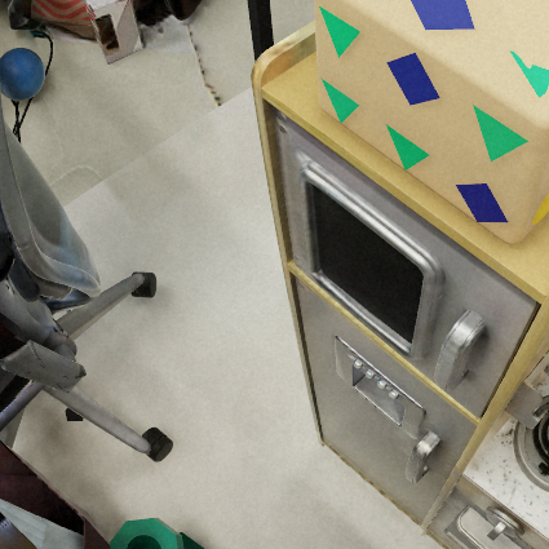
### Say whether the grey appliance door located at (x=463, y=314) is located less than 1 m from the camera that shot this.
yes

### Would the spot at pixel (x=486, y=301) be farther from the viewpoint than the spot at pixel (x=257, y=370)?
no

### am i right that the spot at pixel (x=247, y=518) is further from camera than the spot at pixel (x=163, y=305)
no

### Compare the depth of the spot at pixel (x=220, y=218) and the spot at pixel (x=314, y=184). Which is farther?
the spot at pixel (x=220, y=218)

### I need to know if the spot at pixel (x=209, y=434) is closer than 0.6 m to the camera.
no

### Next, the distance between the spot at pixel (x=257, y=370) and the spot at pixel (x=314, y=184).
1.00 m

